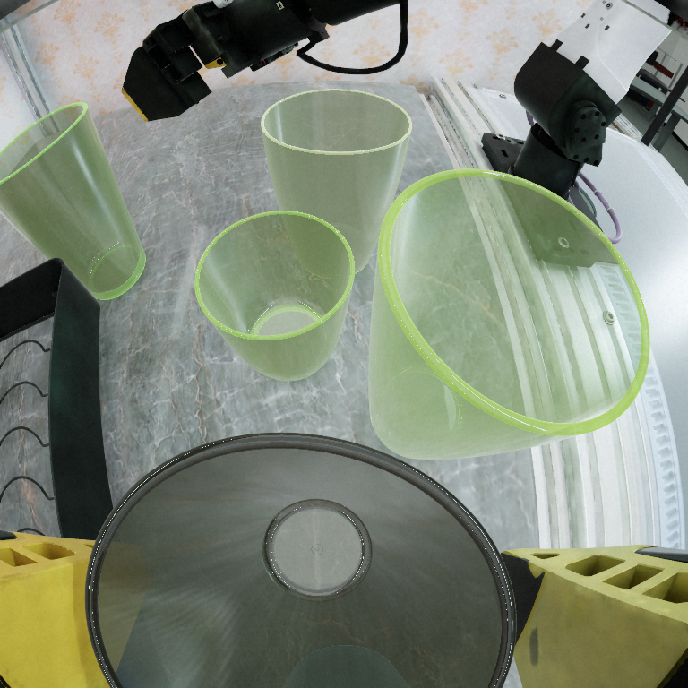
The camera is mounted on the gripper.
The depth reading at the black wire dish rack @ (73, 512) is 4.3 in.
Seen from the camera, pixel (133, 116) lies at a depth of 14.7 in.
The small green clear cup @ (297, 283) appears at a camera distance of 8.3 in.
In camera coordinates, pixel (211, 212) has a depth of 10.7 in.
